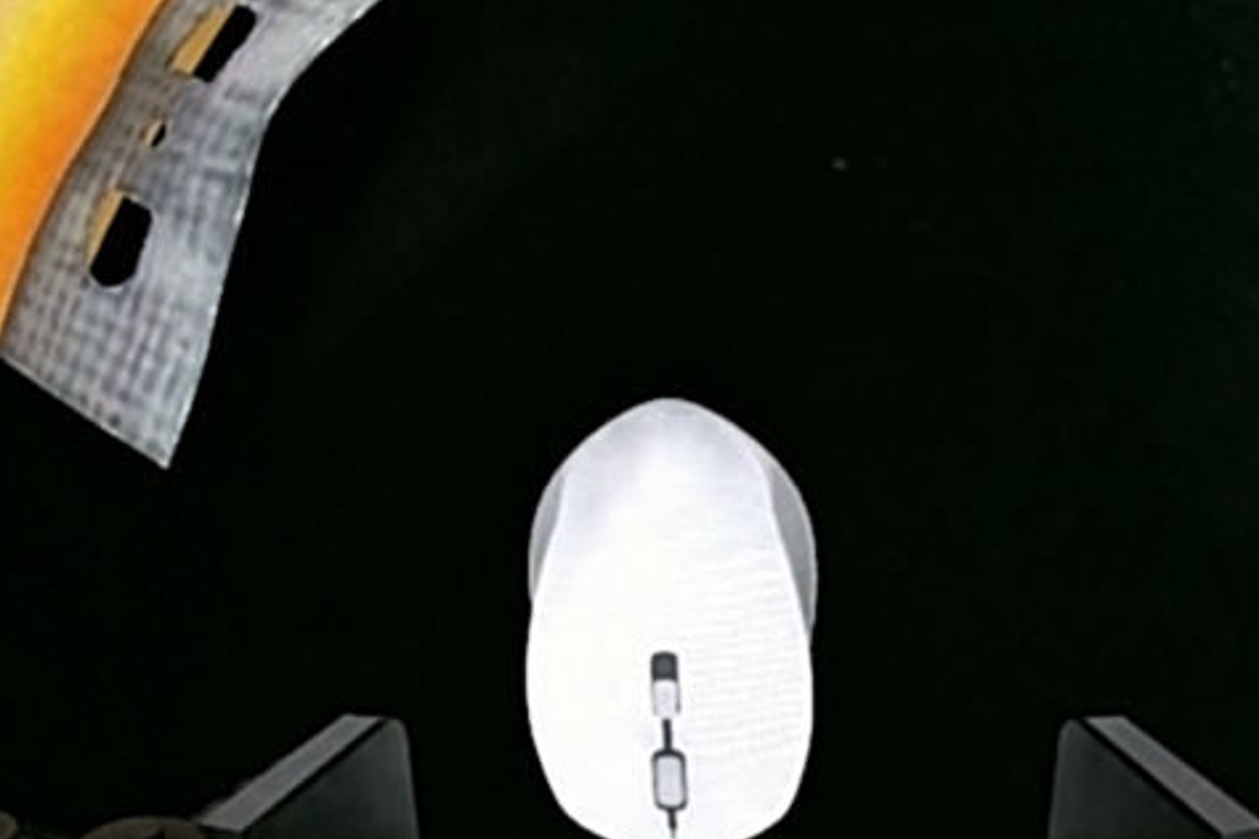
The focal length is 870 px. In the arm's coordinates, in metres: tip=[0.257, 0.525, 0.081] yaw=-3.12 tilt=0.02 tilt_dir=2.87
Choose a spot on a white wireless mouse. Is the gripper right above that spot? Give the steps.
White wireless mouse: at (713, 665)
Where the gripper would land: (728, 662)
Error right in the image: about -0.003 m
Error up in the image: about -0.001 m
Image right, in the arm's axes = (cos(yaw), sin(yaw)) = (cos(-3.12), sin(-3.12)) = (-1.000, -0.022)
Image up, in the arm's axes = (-sin(yaw), cos(yaw)) = (0.022, -1.000)
Move = error right * image right + error up * image up = -0.003 * (-1.000, -0.022) + (-0.001) * (0.022, -1.000) = (0.003, 0.001) m
New position = tip + move = (0.257, 0.525) + (0.003, 0.001) = (0.260, 0.526) m
Distance to move = sqrt(0.003^2 + 0.001^2) = 0.003 m
Lined up (within 0.02 m)? 0.003 < 0.02, so yes
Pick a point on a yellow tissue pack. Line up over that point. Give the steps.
Yellow tissue pack: at (17, 14)
Where the gripper would land: (728, 662)
Error right in the image: about -0.145 m
Error up in the image: about 0.132 m
Image right, in the arm's axes = (cos(yaw), sin(yaw)) = (cos(-3.12), sin(-3.12)) = (-1.000, -0.022)
Image up, in the arm's axes = (-sin(yaw), cos(yaw)) = (0.022, -1.000)
Move = error right * image right + error up * image up = -0.145 * (-1.000, -0.022) + 0.132 * (0.022, -1.000) = (0.148, -0.129) m
New position = tip + move = (0.257, 0.525) + (0.148, -0.129) = (0.405, 0.396) m
Distance to move = sqrt(0.148^2 + (-0.129)^2) = 0.196 m
Lined up before moving (within 0.02 m)? 0.196 >= 0.02, so no
